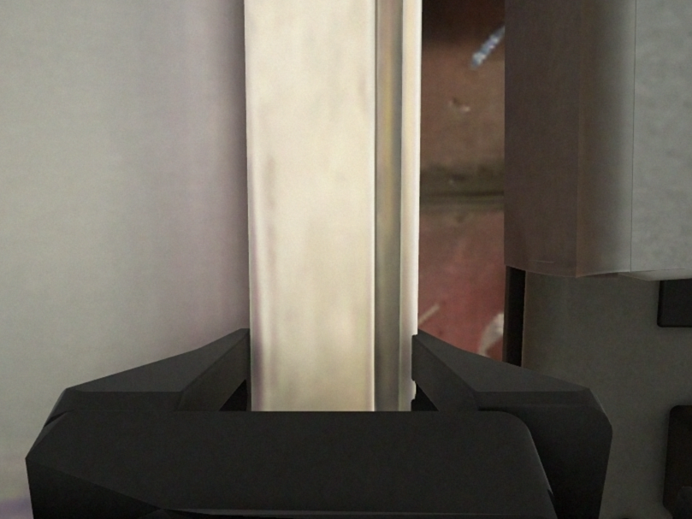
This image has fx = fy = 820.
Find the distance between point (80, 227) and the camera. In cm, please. 20.2
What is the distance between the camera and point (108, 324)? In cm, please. 20.6
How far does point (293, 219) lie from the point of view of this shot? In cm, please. 18.0
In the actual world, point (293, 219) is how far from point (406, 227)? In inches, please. 1.0
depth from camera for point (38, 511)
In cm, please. 11.3
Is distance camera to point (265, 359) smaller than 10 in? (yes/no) yes
